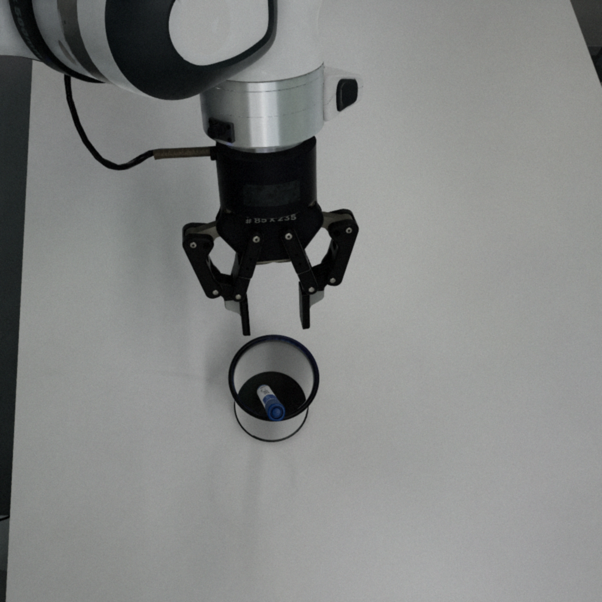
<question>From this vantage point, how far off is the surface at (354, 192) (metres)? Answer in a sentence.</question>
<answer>The estimated depth of the surface at (354, 192) from the camera is 0.950 metres.</answer>
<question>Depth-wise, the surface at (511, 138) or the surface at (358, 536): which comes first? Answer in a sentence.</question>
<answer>Of the surface at (358, 536) and the surface at (511, 138), the one nearer the lens is the surface at (358, 536).</answer>
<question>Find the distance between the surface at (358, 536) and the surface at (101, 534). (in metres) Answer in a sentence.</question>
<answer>The distance separating the surface at (358, 536) and the surface at (101, 534) is roughly 0.266 metres.</answer>
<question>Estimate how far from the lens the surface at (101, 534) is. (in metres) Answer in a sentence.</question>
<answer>From the viewpoint of this photo, the surface at (101, 534) is 0.753 metres away.</answer>
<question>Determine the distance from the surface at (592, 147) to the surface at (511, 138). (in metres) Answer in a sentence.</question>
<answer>The 3D distance between the surface at (592, 147) and the surface at (511, 138) comes to 0.113 metres.</answer>
